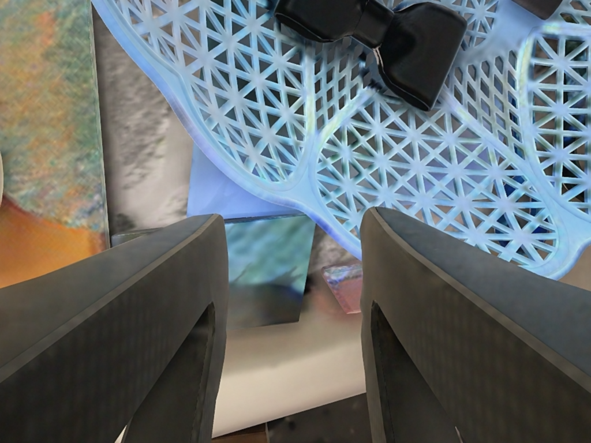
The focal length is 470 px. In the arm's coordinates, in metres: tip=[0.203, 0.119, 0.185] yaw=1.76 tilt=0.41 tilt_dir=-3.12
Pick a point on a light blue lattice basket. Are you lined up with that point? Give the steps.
Light blue lattice basket: pixel (306, 186)
Going straight down, the gripper lands at: (274, 189)
Gap right in the image ≈ 0.008 m
Gap up in the image ≈ 0.005 m
Image right, in the arm's axes = (cos(yaw), sin(yaw)) = (cos(1.76), sin(1.76)) = (-0.188, 0.982)
Image up, in the arm's axes = (-sin(yaw), cos(yaw)) = (-0.982, -0.188)
Move = gap right * image right + gap up * image up = 0.008 * (-0.188, 0.982) + 0.005 * (-0.982, -0.188) = (-0.006, 0.007) m
New position = tip + move = (0.203, 0.119) + (-0.006, 0.007) = (0.197, 0.126) m
Length of the move = sqrt((-0.006)^2 + 0.007^2) = 0.009 m
Lined up (within 0.02 m)? 0.009 < 0.02, so yes
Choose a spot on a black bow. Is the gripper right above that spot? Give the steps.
Black bow: pixel (416, 63)
Going straight down, the gripper lands at: (274, 189)
Gap right in the image ≈ 0.049 m
Gap up in the image ≈ 0.046 m
Image right, in the arm's axes = (cos(yaw), sin(yaw)) = (cos(1.76), sin(1.76)) = (-0.188, 0.982)
Image up, in the arm's axes = (-sin(yaw), cos(yaw)) = (-0.982, -0.188)
Move = gap right * image right + gap up * image up = 0.049 * (-0.188, 0.982) + 0.046 * (-0.982, -0.188) = (-0.054, 0.039) m
New position = tip + move = (0.203, 0.119) + (-0.054, 0.039) = (0.149, 0.158) m
Length of the move = sqrt((-0.054)^2 + 0.039^2) = 0.067 m
Lined up (within 0.02 m)? 0.067 >= 0.02, so no
